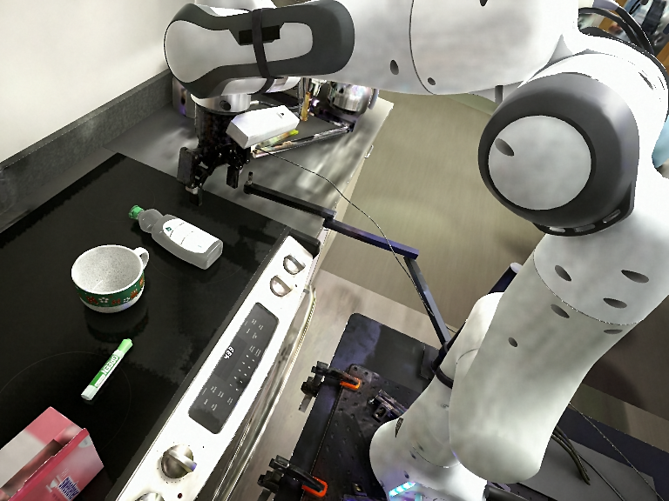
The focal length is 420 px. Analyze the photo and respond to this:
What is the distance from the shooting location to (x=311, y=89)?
4.713ft

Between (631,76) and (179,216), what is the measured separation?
968mm

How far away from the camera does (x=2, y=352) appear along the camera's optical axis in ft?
2.42

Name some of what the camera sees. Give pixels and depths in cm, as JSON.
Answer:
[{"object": "stove knob", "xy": [173, 457], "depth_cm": 68.2}, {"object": "clear plastic bottle", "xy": [169, 231], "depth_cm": 94.8}, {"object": "oven", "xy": [278, 388], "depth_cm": 98.8}]

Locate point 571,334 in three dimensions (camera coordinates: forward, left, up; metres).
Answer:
(0.385, -0.218, -0.077)

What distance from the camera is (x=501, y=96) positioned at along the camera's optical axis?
0.37m

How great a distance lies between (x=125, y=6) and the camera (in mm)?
1068

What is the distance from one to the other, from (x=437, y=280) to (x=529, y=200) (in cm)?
223.5

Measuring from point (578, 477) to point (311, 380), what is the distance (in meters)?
0.59

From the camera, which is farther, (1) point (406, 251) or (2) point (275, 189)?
(2) point (275, 189)

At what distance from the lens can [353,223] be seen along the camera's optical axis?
262.2cm

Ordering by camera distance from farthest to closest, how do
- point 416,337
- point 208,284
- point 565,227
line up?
1. point 416,337
2. point 208,284
3. point 565,227

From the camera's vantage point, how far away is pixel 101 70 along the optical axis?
3.535ft

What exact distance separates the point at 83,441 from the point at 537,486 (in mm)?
816

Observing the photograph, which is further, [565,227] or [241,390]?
[241,390]

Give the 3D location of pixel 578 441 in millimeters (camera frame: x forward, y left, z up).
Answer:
(950, -553, -433)

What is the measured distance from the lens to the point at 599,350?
0.40 metres

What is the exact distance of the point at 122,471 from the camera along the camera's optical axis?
664 mm
